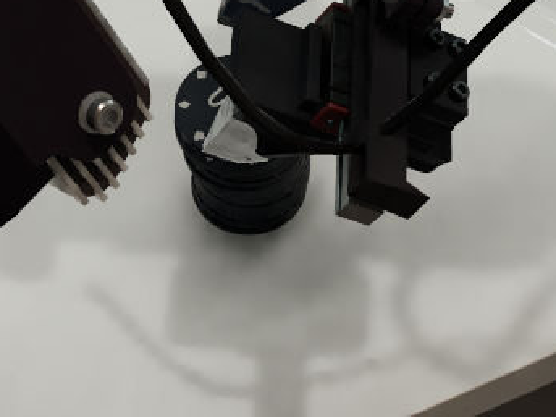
The actual distance between the black chip @ (236, 168) and the point at (243, 328) is close to 0.06 m.
The segment joining the point at (29, 75) and the point at (112, 356) has a length of 0.27 m.
The photo places the point at (191, 147) at a depth of 0.48 m.
